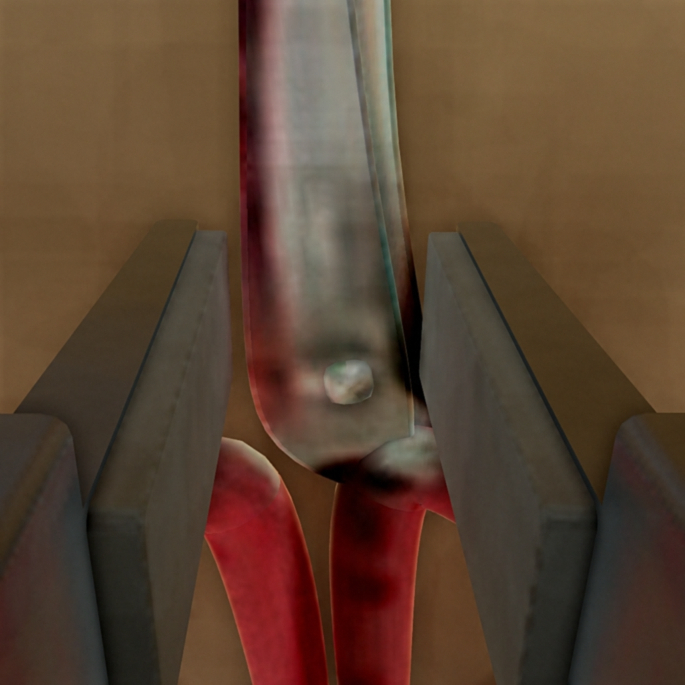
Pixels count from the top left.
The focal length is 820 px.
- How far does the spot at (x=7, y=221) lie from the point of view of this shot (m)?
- 0.134 m.
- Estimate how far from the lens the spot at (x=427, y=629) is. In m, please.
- 0.150 m.
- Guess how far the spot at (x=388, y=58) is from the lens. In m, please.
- 0.080 m.
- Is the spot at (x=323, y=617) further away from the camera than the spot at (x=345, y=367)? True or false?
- True.
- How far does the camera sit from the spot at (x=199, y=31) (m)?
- 0.130 m.
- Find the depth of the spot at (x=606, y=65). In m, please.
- 0.134 m.
